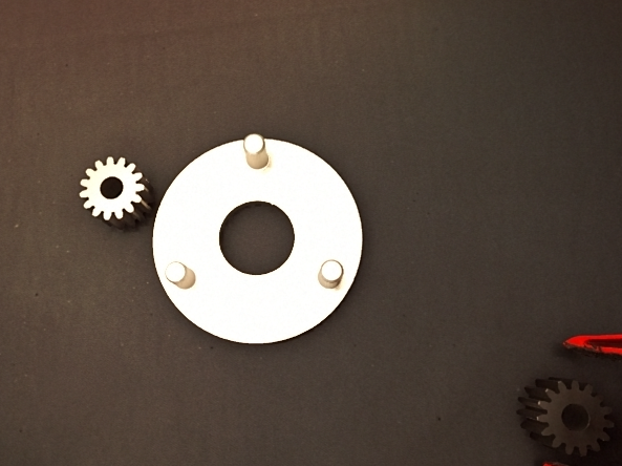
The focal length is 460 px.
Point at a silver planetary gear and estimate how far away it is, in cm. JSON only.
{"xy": [543, 404], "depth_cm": 26.5}
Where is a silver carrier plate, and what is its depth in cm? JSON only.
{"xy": [187, 274], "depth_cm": 28.0}
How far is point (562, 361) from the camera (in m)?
0.292
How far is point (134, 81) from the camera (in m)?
0.336
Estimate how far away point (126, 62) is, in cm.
33.8
